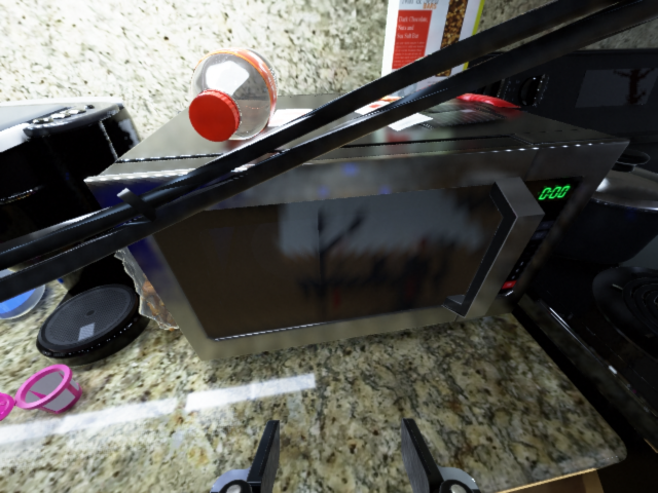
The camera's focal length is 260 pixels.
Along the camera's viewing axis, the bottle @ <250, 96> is 0.207 m out.
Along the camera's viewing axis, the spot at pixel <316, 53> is 0.501 m out.
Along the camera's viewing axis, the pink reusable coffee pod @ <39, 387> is 0.326 m out.
